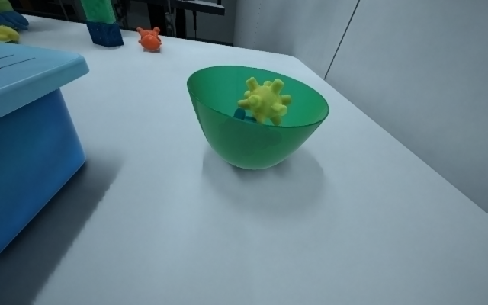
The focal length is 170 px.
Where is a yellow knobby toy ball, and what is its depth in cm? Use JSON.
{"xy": [264, 107], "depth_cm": 20.9}
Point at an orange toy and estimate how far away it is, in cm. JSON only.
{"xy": [152, 43], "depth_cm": 49.9}
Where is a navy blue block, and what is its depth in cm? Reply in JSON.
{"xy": [101, 30], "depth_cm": 45.6}
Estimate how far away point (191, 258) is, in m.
0.131
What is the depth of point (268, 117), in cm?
22.0
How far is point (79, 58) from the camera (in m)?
0.140
